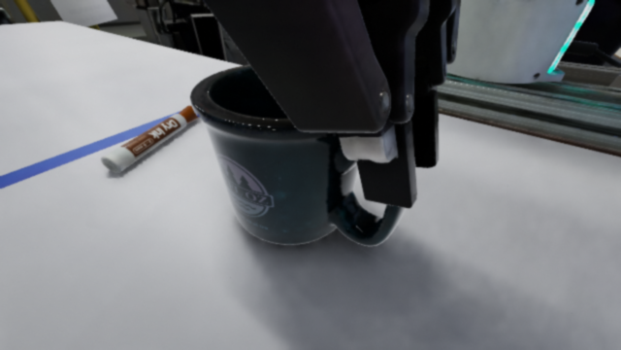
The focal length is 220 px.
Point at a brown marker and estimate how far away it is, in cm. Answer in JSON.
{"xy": [169, 126], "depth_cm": 24.8}
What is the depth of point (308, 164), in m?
0.107
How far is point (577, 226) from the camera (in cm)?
17.1
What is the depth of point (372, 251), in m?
0.151
